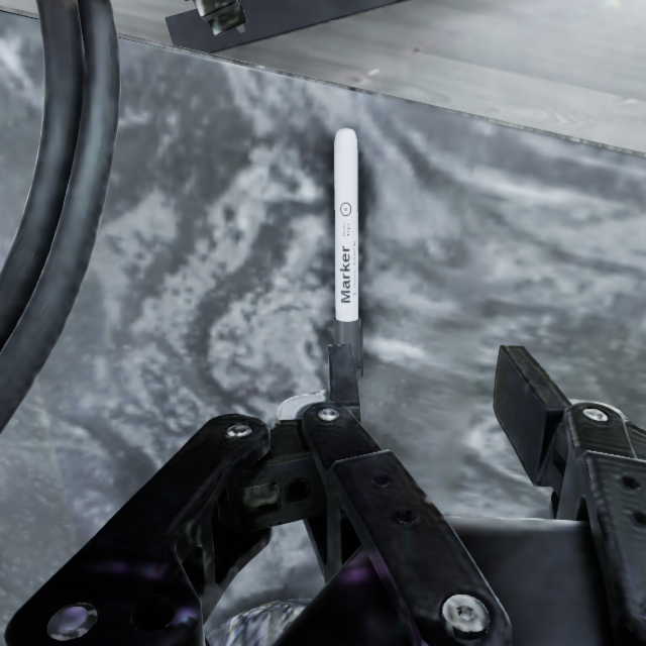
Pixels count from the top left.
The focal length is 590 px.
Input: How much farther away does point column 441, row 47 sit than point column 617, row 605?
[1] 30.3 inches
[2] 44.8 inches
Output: 2
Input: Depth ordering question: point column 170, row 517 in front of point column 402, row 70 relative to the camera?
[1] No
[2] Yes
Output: 2
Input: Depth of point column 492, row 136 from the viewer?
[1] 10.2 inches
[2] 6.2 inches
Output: 1
